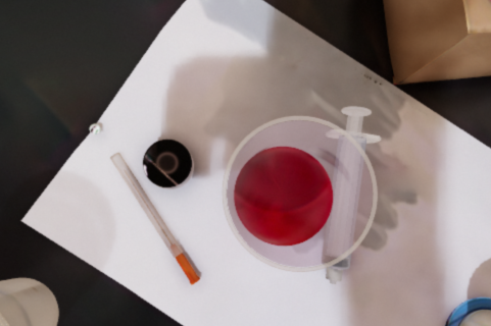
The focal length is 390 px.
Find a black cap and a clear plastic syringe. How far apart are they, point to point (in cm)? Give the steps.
Black cap: pixel (172, 163), depth ≈ 23.7 cm
Clear plastic syringe: pixel (356, 121), depth ≈ 25.2 cm
Offset across the image ≈ 12.2 cm
Depth offset = 25.2 - 23.7 = 1.5 cm
Straight-line distance = √(offset across the image² + depth offset²) = √(12.2² + 1.5²) = 12.3 cm
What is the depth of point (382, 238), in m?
0.259
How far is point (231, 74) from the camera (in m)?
0.262
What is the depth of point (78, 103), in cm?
25.8
